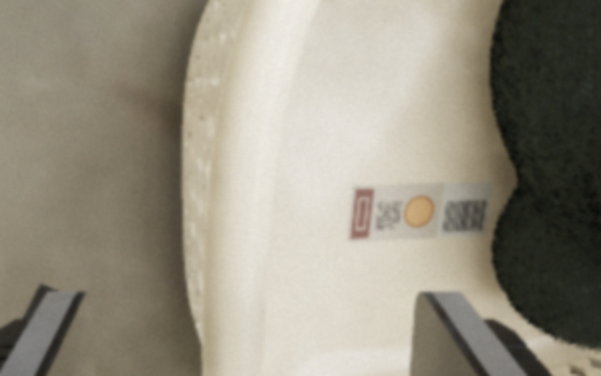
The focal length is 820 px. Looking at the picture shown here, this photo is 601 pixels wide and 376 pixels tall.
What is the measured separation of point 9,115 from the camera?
0.23m

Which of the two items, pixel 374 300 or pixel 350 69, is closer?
pixel 350 69

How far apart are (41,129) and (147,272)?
0.06m

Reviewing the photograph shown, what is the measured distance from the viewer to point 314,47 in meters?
0.27

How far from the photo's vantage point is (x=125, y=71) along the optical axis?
24.9cm

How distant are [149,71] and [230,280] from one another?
5.17 inches

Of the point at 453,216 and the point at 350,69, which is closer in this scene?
the point at 350,69

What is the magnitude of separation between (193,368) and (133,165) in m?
0.08

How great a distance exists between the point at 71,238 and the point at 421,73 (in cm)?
13.3

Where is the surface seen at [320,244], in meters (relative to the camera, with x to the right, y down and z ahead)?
(0.007, 0.020, 0.289)

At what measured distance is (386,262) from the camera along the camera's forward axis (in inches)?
11.99

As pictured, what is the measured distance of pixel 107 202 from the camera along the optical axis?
0.26 metres

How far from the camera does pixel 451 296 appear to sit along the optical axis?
138mm

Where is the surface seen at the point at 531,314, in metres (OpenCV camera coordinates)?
(0.081, 0.045, 0.295)

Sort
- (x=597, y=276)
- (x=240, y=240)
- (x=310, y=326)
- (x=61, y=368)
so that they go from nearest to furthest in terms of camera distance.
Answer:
1. (x=61, y=368)
2. (x=240, y=240)
3. (x=597, y=276)
4. (x=310, y=326)

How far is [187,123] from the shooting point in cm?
23.9

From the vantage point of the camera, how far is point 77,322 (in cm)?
12.6

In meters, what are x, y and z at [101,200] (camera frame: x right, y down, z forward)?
(-0.063, 0.004, 0.254)

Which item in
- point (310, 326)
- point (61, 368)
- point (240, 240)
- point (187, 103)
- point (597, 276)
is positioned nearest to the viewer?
point (61, 368)

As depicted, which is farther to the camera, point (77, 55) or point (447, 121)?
point (447, 121)

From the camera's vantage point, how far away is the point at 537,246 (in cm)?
28.3

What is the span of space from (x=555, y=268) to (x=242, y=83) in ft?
0.58

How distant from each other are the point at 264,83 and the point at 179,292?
0.15m
